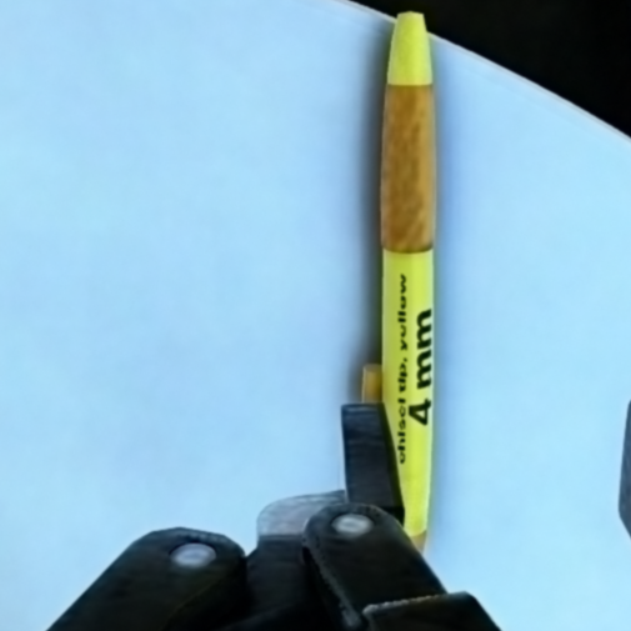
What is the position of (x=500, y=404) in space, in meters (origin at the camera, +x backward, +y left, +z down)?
(-0.248, -0.045, 0.021)

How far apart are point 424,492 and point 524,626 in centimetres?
5.5

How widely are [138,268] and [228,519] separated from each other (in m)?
0.067

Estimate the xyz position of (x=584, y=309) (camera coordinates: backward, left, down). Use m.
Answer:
(-0.240, -0.063, -0.001)

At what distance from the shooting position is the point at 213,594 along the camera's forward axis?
0.361ft

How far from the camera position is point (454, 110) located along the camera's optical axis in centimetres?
22.5

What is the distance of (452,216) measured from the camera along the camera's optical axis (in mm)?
233

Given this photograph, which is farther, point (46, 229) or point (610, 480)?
point (610, 480)

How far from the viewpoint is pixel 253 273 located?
0.236m

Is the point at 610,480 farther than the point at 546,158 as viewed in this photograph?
Yes

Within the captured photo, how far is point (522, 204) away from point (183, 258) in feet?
0.256

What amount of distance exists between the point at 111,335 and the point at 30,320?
18 millimetres

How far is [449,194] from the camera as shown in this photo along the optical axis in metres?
0.231

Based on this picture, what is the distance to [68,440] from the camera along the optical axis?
248mm

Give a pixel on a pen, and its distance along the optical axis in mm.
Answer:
(406,374), 231 mm

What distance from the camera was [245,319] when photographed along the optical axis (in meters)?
0.239

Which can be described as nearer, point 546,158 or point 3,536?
point 546,158

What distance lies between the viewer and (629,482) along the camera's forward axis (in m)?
0.165
